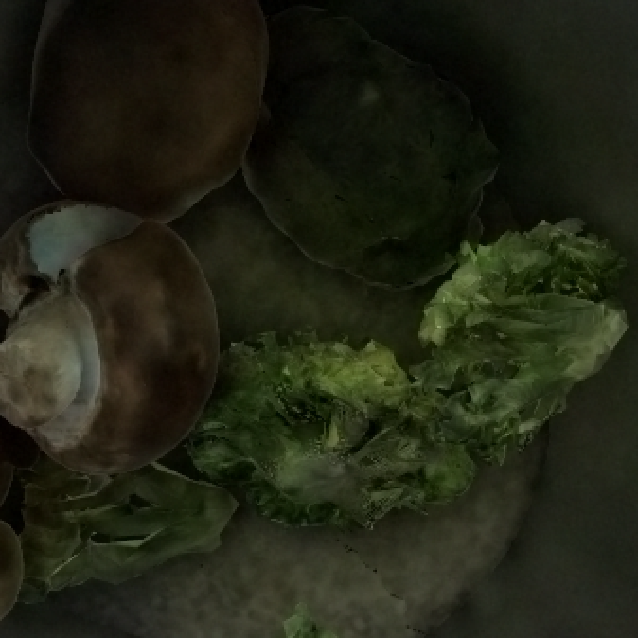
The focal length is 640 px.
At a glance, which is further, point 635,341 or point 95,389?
point 635,341

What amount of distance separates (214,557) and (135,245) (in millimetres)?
95

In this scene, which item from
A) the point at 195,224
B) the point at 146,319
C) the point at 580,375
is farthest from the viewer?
the point at 195,224

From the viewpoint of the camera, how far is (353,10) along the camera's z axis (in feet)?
0.474

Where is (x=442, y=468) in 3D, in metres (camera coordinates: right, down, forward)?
(0.026, 0.032, 0.143)

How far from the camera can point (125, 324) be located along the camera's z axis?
111mm

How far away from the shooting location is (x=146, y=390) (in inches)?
4.48

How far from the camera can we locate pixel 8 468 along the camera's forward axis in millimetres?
147

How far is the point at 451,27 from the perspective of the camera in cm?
13.8

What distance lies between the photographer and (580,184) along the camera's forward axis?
0.149m

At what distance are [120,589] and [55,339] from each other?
0.299 ft

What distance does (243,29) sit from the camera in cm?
11.7

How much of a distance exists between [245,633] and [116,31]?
15.2 centimetres

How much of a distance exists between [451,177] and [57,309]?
86mm

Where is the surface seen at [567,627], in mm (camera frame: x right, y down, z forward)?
(56, 70, 154)

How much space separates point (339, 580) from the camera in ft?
0.565

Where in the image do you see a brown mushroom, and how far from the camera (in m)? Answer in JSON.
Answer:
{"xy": [144, 322], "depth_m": 0.112}

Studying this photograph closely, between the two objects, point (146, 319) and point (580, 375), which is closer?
point (146, 319)
